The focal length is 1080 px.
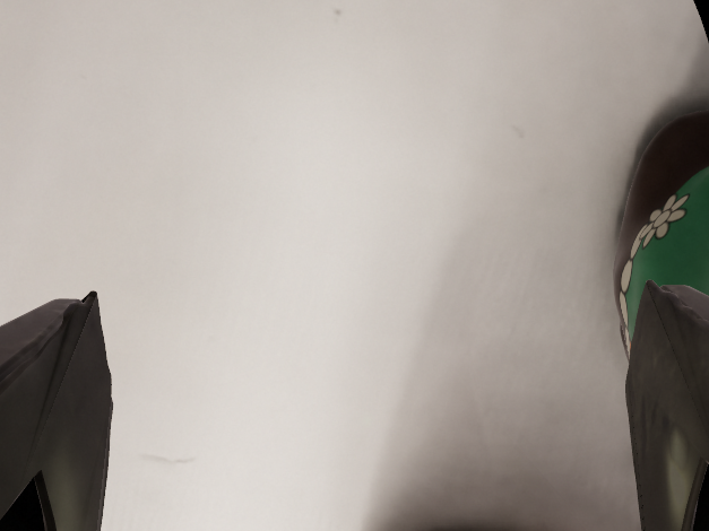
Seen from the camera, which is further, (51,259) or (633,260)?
(51,259)

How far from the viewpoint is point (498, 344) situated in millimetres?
360

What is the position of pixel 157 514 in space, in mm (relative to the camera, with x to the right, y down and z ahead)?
(-70, 88, 386)

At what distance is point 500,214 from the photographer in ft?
1.136

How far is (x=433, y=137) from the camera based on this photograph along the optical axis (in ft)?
1.114

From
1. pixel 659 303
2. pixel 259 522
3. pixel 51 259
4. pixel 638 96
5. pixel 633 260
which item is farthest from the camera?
pixel 259 522

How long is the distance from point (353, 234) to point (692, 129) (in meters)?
0.110

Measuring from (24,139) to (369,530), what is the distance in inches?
7.02

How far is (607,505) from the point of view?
37.7 cm

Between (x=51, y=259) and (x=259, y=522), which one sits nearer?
(x=51, y=259)

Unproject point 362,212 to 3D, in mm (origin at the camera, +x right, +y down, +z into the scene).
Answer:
(3, -17, 348)

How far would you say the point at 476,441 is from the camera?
1.219 feet

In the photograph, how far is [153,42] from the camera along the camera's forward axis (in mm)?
334

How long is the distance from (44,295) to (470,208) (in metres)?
0.145

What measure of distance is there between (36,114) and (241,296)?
0.088 metres

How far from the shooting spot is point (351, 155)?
1.123 feet

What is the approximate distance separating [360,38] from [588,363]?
0.131 meters

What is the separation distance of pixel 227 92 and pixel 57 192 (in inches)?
2.59

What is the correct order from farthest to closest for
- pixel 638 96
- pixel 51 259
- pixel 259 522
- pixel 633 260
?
pixel 259 522
pixel 51 259
pixel 638 96
pixel 633 260

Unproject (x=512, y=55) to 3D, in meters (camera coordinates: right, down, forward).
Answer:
(0.049, -0.065, 0.330)

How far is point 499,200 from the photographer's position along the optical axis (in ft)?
1.131

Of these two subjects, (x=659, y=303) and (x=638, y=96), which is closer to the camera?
(x=659, y=303)

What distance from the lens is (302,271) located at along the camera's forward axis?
1.166ft
